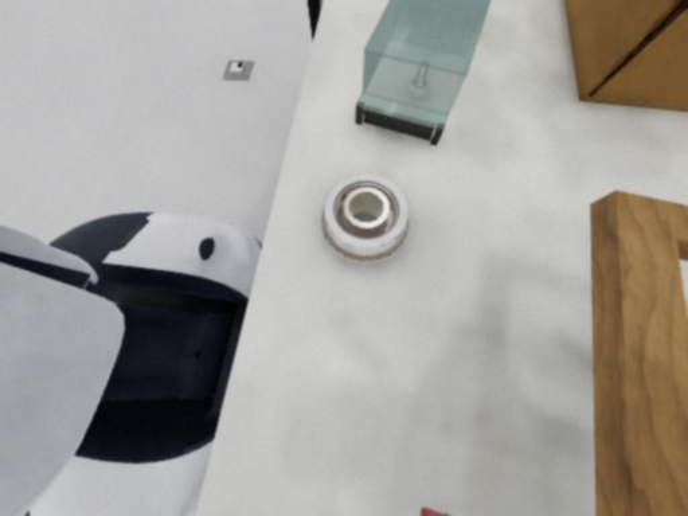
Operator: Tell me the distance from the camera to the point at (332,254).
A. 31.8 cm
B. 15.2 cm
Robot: B.
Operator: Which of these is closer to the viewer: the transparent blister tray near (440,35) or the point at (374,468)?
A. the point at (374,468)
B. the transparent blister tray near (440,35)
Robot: A.
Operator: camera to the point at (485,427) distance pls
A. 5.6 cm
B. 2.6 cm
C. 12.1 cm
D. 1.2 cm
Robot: C.
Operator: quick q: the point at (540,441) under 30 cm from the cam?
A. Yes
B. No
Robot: A.
